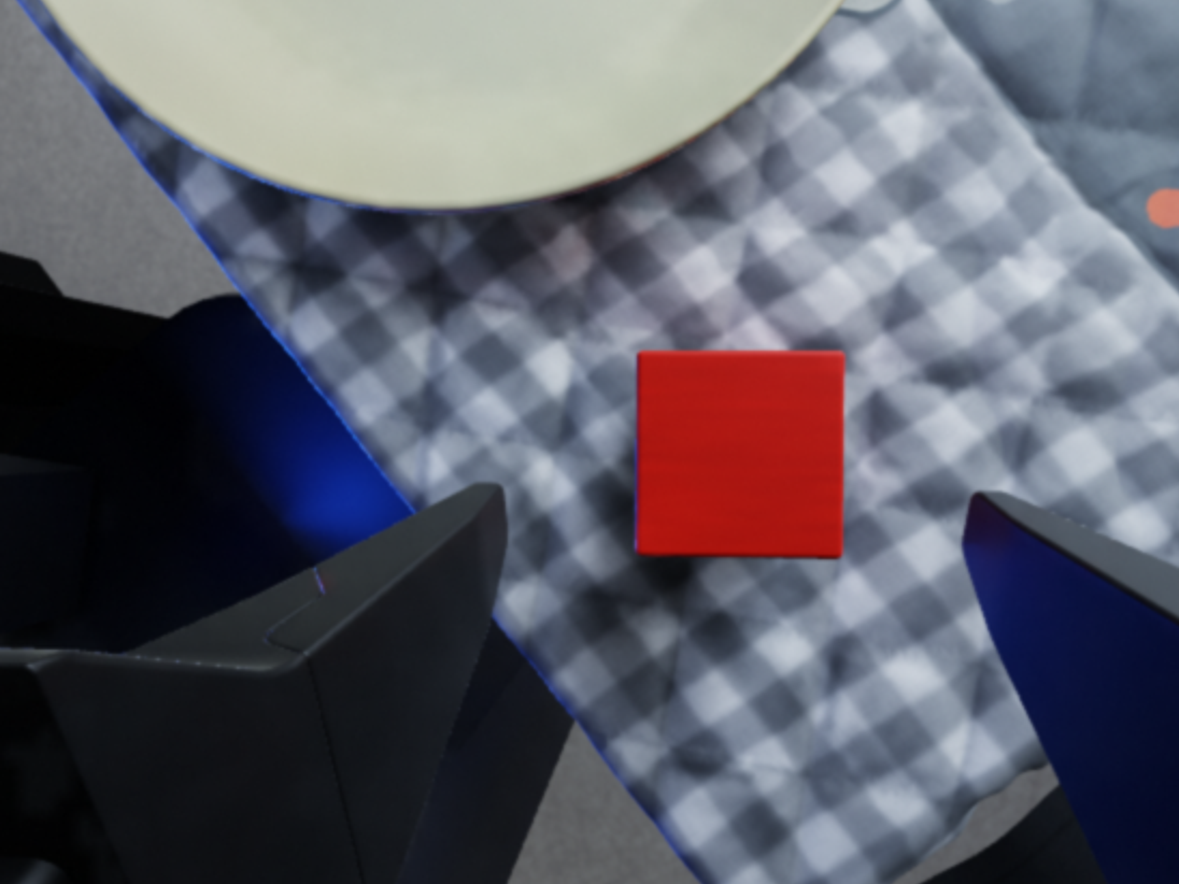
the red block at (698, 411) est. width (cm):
3.1
